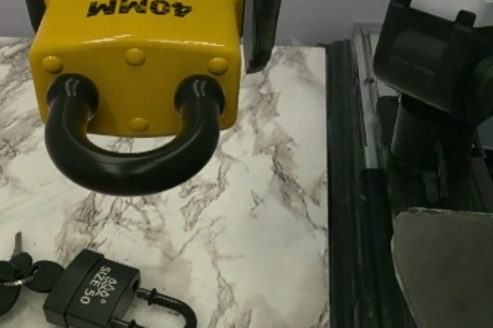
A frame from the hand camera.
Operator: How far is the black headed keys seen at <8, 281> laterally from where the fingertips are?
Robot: That's 0.131 m left.
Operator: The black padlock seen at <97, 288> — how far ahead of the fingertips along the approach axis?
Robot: Still 0.163 m.
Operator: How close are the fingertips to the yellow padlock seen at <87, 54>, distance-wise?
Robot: It's 0.031 m.
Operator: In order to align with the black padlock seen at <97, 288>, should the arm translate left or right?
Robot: left
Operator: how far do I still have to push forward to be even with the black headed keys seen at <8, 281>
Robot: Approx. 0.178 m.
